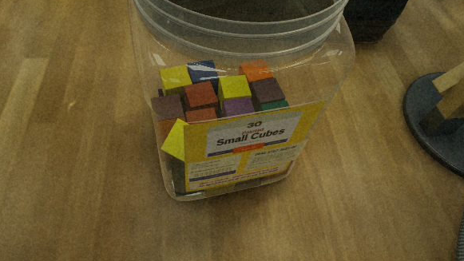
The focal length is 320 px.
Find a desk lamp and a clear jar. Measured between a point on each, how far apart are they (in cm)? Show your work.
Desk lamp: pixel (461, 132), depth ≈ 33.9 cm
Clear jar: pixel (254, 49), depth ≈ 14.2 cm
Gap across the image ≈ 24.0 cm
Depth gap = 33.9 - 14.2 = 19.7 cm
Distance = sqrt(gap across the image^2 + depth gap^2) = sqrt(24.0^2 + 19.7^2) = 31.0 cm
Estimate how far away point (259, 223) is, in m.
0.276
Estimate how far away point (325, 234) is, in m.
0.274
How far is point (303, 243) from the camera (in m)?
0.268
